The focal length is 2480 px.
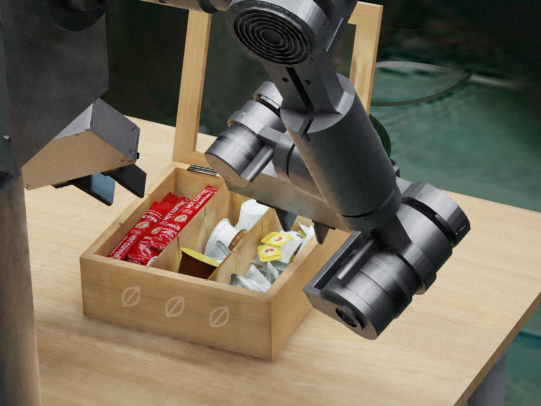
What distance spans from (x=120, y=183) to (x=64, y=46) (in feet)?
1.772

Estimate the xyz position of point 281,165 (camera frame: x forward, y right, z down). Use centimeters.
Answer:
(235.2, 1.0, -3.5)

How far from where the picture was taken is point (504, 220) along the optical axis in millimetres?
2907

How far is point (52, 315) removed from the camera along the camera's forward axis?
274.9cm

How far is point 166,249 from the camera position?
2.717 meters

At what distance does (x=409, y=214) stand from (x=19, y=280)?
38.8 cm

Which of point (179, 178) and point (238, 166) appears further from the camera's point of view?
point (179, 178)

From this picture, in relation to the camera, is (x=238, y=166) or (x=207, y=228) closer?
(x=238, y=166)

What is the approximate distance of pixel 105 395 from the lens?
2.614 metres

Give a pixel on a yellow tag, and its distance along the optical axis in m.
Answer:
(266, 255), 2.756 m

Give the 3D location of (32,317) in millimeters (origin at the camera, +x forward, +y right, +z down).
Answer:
(2392, -229, 111)

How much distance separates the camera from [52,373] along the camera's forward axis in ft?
8.697

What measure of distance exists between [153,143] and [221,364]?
1.629 feet

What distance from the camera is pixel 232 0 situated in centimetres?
199.7

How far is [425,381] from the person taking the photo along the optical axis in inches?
103.30

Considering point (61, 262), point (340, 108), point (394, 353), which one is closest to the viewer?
point (340, 108)

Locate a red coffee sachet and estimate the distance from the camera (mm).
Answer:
(127,243), 2748 mm

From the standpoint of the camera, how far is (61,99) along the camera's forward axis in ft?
7.251

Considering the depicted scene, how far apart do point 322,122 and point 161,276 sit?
2.125ft
